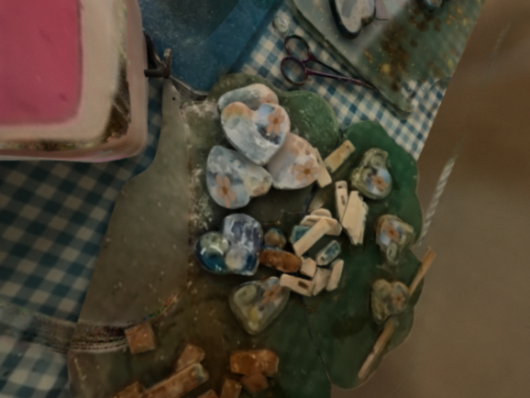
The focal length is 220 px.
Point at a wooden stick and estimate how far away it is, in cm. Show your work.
Position in the image: (382, 335)
Edges: (357, 376), (395, 313)
Apparent span = √((395 − 357)² + (376 − 313)²) = 74 px
Actual span ≈ 7.4 cm
Distance from the camera = focal length × actual span ÷ apparent span = 220 × 7.4 ÷ 74 = 22.0 cm
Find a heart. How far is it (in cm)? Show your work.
Position in the image: (259, 147)
Edges: (231, 103), (280, 147)
Apparent span = √((280 − 231)² + (147 − 103)²) = 66 px
Actual span ≈ 4.8 cm
Distance from the camera = focal length × actual span ÷ apparent span = 220 × 4.8 ÷ 66 = 16.0 cm
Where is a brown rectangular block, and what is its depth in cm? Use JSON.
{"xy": [172, 391], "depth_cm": 15.6}
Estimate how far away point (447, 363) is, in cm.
30.4
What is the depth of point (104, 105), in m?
0.094
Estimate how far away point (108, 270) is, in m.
0.147
